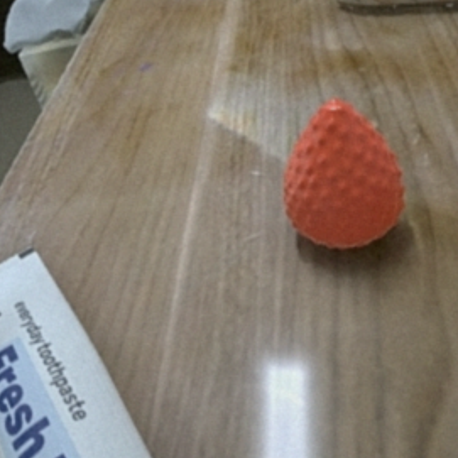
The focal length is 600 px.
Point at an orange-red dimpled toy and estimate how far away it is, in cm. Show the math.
Pixel: (328, 163)
Edge pixels: (295, 228), (385, 138)
Apparent size = √((385 − 295)² + (228 − 138)²) = 127 px
Physical size ≈ 4.2 cm
Distance from the camera = focal length × physical size / apparent size = 600 × 4.2 / 127 = 19.8 cm
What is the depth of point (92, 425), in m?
0.162
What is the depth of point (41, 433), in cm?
16.3
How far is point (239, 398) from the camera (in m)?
0.183
